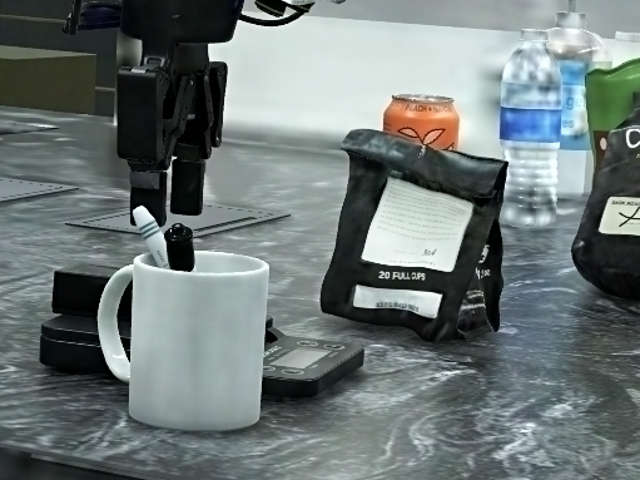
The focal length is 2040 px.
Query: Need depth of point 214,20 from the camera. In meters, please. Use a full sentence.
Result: Measured from the camera, point 214,20 is 1.3 m away.
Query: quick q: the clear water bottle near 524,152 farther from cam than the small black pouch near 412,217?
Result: yes
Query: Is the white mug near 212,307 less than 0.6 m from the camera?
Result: no
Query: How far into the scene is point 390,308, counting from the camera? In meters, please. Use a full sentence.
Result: The camera sees point 390,308 at a depth of 1.5 m.
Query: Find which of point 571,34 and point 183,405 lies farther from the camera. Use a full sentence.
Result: Looking at point 571,34 and point 183,405, the one further back is point 571,34.
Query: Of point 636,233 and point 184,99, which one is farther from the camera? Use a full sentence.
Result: Given point 184,99 and point 636,233, the farther one from the lens is point 636,233.
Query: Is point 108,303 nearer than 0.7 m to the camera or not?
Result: no
